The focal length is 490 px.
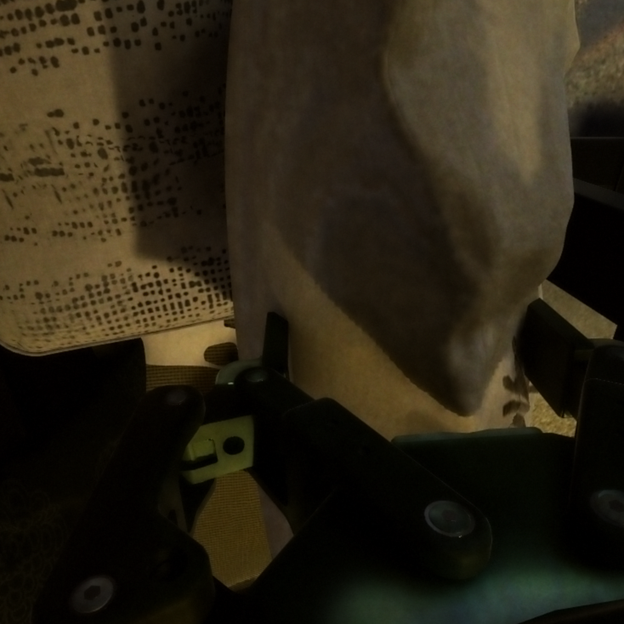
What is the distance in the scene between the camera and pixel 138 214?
37.4 cm

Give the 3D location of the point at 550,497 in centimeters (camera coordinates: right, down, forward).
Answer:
(3.9, 3.1, 8.1)

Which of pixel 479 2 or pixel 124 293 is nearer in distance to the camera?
pixel 479 2

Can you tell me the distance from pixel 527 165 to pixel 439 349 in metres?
0.04

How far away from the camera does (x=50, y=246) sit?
375 mm

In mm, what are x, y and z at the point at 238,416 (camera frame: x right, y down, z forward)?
(-17, 24, 114)

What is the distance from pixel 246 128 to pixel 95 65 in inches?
9.08

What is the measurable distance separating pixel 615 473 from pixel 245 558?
838 millimetres

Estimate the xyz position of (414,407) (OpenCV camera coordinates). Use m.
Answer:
(0.027, 0.025, 0.129)

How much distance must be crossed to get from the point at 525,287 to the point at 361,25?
0.07 meters

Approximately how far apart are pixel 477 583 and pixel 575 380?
0.08 m

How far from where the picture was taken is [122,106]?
33.0 cm

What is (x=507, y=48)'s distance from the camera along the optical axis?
0.10 metres

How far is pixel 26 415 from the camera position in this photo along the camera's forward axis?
0.61 meters

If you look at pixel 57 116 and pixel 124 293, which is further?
pixel 124 293

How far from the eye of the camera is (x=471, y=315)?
4.21 inches

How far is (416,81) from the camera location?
0.09 metres

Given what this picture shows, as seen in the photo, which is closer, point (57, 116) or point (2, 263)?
point (57, 116)

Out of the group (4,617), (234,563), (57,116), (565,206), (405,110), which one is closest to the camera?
(405,110)

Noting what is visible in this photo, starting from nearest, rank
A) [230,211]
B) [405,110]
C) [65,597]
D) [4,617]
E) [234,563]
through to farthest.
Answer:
[65,597], [405,110], [230,211], [4,617], [234,563]

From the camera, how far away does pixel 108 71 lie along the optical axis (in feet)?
1.04

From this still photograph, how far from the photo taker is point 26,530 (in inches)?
15.49

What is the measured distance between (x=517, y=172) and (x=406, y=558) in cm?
7.7
